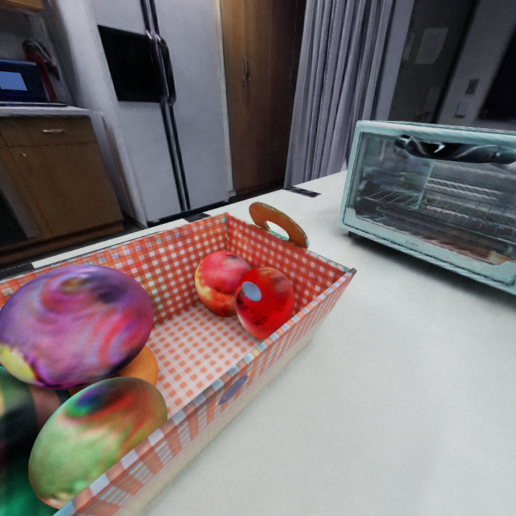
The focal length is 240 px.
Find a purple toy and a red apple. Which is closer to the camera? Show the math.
Purple toy: at (47, 345), depth ≈ 11.9 cm
Red apple: at (269, 291), depth ≈ 21.4 cm
Comparison: 11.9 < 21.4
Closer: purple toy
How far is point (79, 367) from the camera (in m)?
0.126
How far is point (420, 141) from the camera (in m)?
0.298
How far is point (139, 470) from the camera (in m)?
0.102
